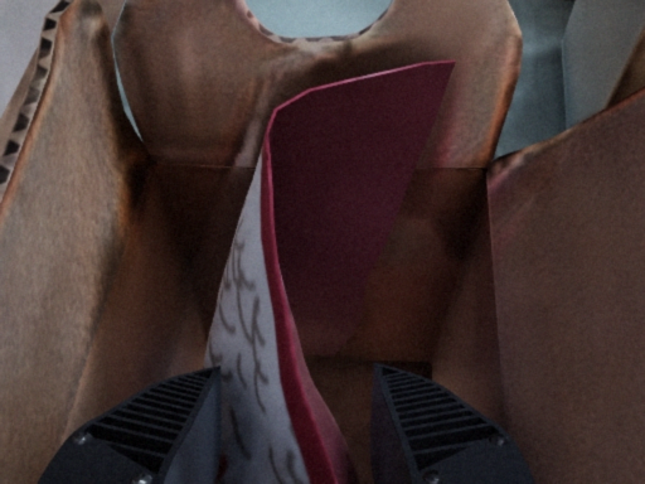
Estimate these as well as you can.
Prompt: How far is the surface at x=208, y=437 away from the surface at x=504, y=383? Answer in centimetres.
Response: 7.1 cm.

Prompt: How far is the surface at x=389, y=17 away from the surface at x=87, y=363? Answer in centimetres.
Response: 11.1 cm.

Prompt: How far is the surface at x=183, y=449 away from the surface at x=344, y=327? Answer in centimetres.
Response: 11.9 cm.

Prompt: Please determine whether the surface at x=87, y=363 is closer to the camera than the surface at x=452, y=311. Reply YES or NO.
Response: YES.

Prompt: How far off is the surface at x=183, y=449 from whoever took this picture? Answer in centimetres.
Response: 15.0 cm.

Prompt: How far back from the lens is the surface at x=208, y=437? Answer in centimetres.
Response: 17.4 cm.

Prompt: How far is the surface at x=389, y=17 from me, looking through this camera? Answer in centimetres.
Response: 18.0 cm.

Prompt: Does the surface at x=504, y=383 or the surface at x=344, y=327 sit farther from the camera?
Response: The surface at x=344, y=327.

